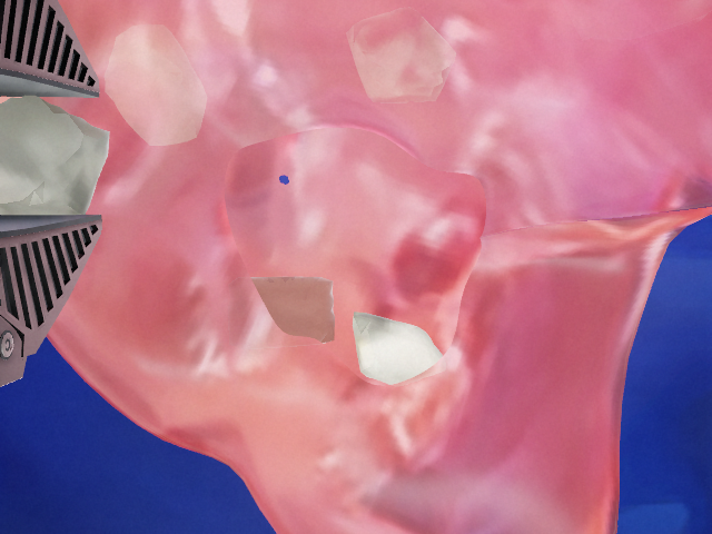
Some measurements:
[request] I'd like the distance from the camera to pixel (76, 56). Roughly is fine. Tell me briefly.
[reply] Looks like 19 cm.
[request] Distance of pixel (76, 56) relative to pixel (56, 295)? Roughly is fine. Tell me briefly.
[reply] Roughly 5 cm.
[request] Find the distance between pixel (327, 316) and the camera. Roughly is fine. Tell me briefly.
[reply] I'd say 27 cm.
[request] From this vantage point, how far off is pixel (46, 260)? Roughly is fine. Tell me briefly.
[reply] Roughly 17 cm from the viewpoint.
